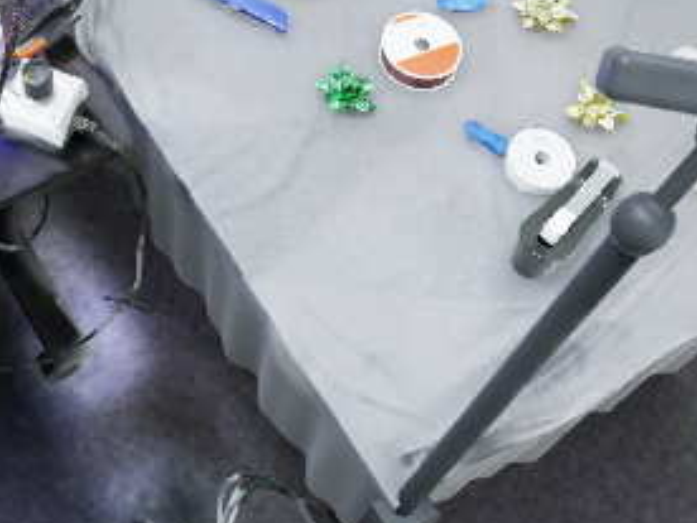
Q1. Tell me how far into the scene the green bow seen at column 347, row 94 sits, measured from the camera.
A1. 1.39 meters or so.

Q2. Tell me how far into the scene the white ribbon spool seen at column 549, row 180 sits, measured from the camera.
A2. Somewhere near 1.39 meters.

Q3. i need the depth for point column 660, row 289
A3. Somewhere near 1.37 meters.

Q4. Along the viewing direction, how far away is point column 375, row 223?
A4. The depth is 1.34 meters.

